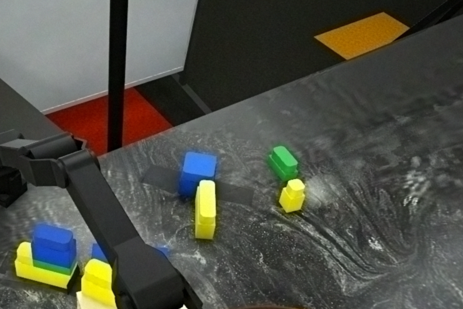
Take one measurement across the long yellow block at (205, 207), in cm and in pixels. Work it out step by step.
Real span ≈ 10.9 cm
Opposite edges: (205, 180), (205, 238)
Span in the image = 238 - 180 = 58 px
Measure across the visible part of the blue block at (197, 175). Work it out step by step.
Real span ≈ 8.3 cm
Opposite edges: (194, 196), (201, 154)
Span in the image = √((201 - 194)² + (196 - 154)²) = 43 px
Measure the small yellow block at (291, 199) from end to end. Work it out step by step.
Real span ≈ 6.7 cm
Opposite edges: (287, 212), (298, 179)
Span in the image = √((298 - 287)² + (212 - 179)²) = 35 px
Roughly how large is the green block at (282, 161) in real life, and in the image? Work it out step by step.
Real span ≈ 7.1 cm
Opposite edges: (273, 150), (295, 177)
Span in the image = √((295 - 273)² + (177 - 150)²) = 35 px
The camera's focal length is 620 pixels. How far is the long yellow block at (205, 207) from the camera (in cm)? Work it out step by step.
Distance from the camera = focal length · real span / span in the image = 620 · 10.9 / 58 = 116.5 cm
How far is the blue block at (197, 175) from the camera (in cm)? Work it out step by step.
Distance from the camera = focal length · real span / span in the image = 620 · 8.3 / 43 = 119.7 cm
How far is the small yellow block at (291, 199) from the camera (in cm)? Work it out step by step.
Distance from the camera = focal length · real span / span in the image = 620 · 6.7 / 35 = 118.7 cm
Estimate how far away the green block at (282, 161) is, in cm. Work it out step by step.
Distance from the camera = focal length · real span / span in the image = 620 · 7.1 / 35 = 125.8 cm
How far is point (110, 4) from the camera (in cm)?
114.7
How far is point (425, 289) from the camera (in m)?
1.086
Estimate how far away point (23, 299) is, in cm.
100.0
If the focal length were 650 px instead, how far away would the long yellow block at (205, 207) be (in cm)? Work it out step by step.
Distance from the camera = focal length · real span / span in the image = 650 · 10.9 / 58 = 122.2 cm
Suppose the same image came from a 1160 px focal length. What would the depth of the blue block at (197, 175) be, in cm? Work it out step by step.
Distance from the camera = focal length · real span / span in the image = 1160 · 8.3 / 43 = 223.9 cm
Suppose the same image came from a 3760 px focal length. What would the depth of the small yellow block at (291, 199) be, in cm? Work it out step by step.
Distance from the camera = focal length · real span / span in the image = 3760 · 6.7 / 35 = 719.8 cm
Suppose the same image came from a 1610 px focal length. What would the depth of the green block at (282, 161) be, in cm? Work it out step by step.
Distance from the camera = focal length · real span / span in the image = 1610 · 7.1 / 35 = 326.6 cm
